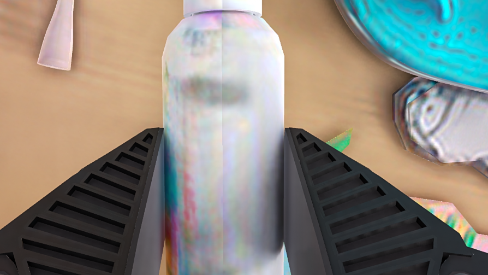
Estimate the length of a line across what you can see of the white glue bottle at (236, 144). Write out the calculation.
True span ≈ 2.9 cm
Opposite edges: (163, 144), (283, 144)
Apparent span = 283 - 163 = 120 px
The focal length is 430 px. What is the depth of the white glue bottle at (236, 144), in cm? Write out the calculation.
Distance = focal length × true span / apparent span = 430 × 2.9 / 120 = 10.4 cm
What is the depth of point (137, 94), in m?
0.187
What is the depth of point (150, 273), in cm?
9.0
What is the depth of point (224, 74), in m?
0.095
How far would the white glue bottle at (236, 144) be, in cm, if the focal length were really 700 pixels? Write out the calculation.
Distance = focal length × true span / apparent span = 700 × 2.9 / 120 = 16.9 cm
